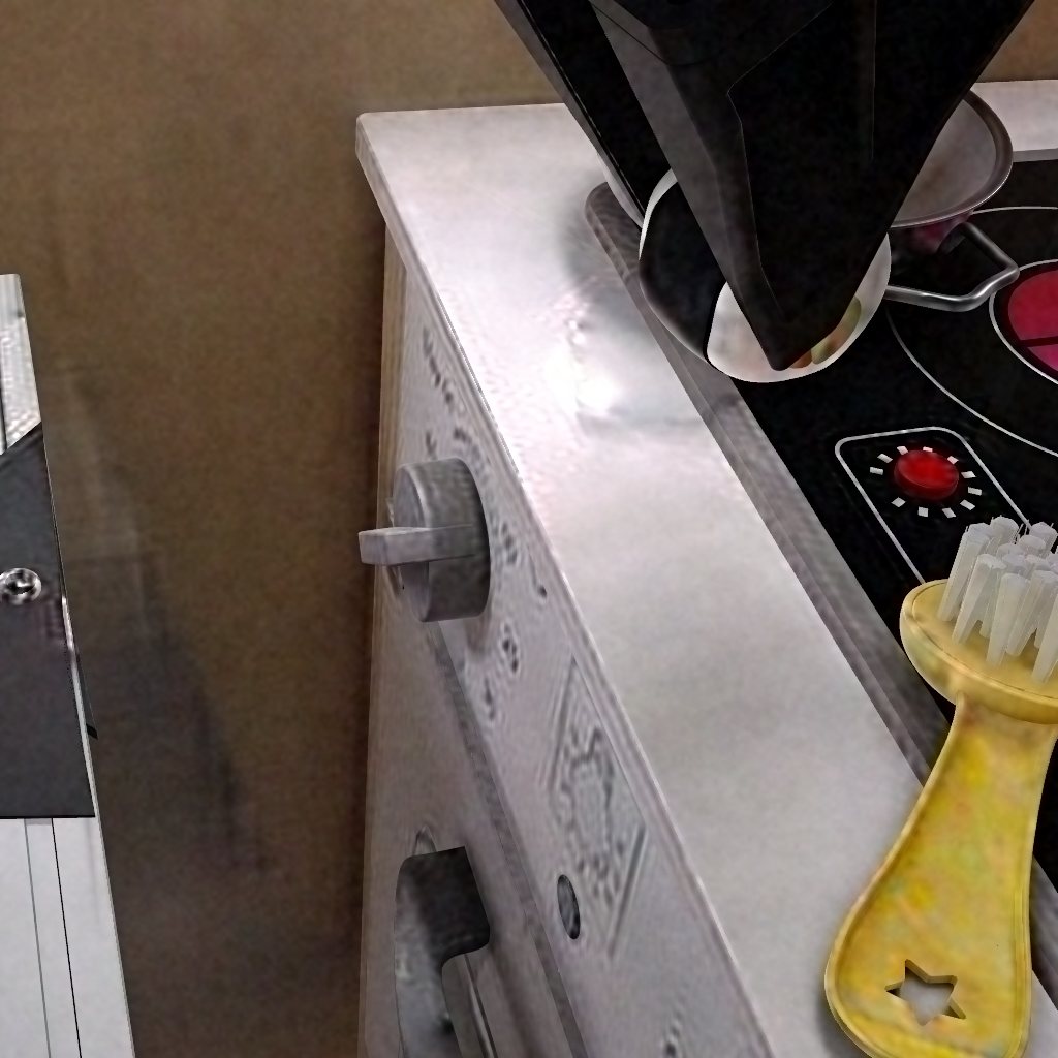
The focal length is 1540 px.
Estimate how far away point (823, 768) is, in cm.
24.8
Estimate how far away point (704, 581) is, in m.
0.278
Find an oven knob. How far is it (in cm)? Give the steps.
Pixel: (455, 539)
Endpoints: (414, 463), (434, 621)
Size in the image = sqrt((434 - 414)^2 + (621 - 463)^2) = 159 px
True size ≈ 3.7 cm
Depth = focal length * true size / size in the image = 1540 * 3.7 / 159 = 35.8 cm
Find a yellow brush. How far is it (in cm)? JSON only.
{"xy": [973, 854], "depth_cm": 22.8}
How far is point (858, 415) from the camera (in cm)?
31.2
